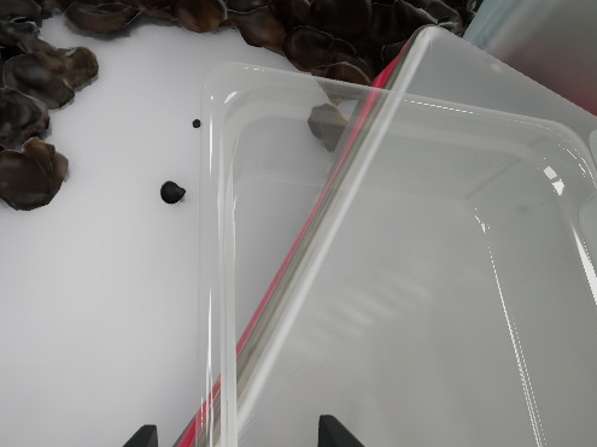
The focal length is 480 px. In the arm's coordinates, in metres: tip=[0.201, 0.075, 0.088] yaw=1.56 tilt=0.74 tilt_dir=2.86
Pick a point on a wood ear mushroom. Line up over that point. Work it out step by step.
Wood ear mushroom: at (23, 175)
Going straight down, the gripper lands at: (233, 443)
Gap right in the picture: about -0.083 m
Gap up in the picture: about 0.121 m
Picture right, in the arm's axes = (cos(yaw), sin(yaw)) = (cos(1.56), sin(1.56)) = (0.011, 1.000)
Picture up, in the arm's axes = (-sin(yaw), cos(yaw)) = (-1.000, 0.011)
Move = gap right * picture right + gap up * picture up = -0.083 * (0.011, 1.000) + 0.121 * (-1.000, 0.011) = (-0.122, -0.082) m
Goal = tip + move = (0.201, 0.075) + (-0.122, -0.082) = (0.079, -0.007) m
Distance to move = sqrt((-0.122)^2 + (-0.082)^2) = 0.147 m
Already lined up (within 0.02 m)? 0.147 >= 0.02, so no
